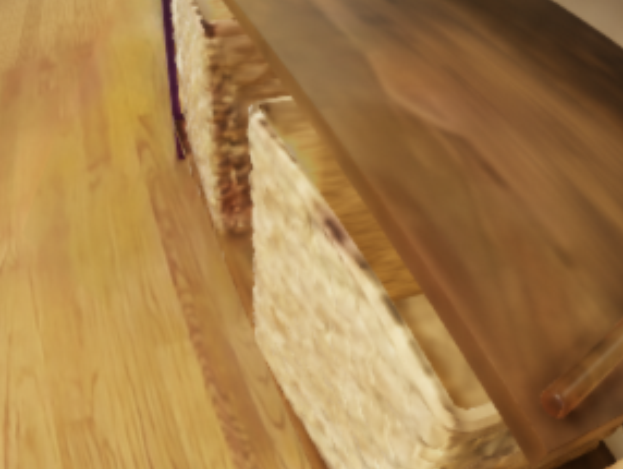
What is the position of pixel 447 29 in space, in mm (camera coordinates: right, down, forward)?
(104, -163, 414)

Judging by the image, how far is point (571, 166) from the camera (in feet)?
0.95

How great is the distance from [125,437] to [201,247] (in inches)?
13.47

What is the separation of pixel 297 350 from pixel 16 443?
417 mm

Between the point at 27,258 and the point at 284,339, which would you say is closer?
the point at 284,339

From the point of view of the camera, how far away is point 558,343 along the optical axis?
0.20 m

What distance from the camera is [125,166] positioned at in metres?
1.04

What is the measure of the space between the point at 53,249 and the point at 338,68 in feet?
2.29

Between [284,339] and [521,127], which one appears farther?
[284,339]

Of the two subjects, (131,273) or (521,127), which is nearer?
(521,127)

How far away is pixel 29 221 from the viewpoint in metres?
0.92

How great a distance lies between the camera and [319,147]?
0.50 m

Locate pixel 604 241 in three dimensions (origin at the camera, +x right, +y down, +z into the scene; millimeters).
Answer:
(142, 0, 248)

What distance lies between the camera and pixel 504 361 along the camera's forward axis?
0.20 metres

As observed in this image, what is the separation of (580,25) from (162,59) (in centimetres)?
114.2

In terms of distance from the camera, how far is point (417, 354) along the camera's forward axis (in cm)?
27.9

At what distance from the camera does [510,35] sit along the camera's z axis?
0.42 metres

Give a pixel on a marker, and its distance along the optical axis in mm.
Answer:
(593, 367), 181 mm
